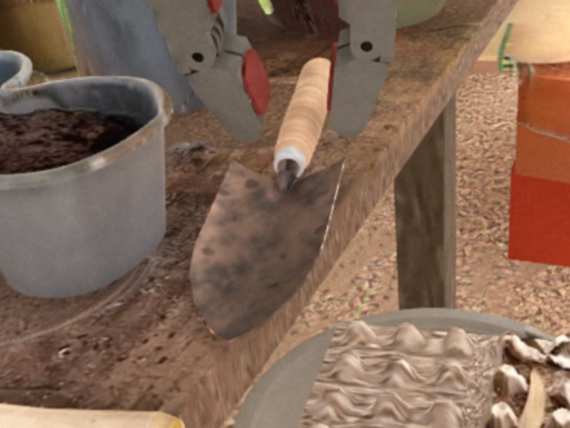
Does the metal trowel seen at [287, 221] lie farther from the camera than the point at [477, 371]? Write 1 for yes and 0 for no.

0

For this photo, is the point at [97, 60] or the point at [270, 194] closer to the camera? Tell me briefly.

The point at [270, 194], it seems.

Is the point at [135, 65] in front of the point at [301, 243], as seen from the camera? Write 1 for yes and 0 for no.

0

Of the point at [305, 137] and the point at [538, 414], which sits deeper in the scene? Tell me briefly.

It's the point at [538, 414].

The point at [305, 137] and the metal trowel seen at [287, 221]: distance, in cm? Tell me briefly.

I get 6.8cm.

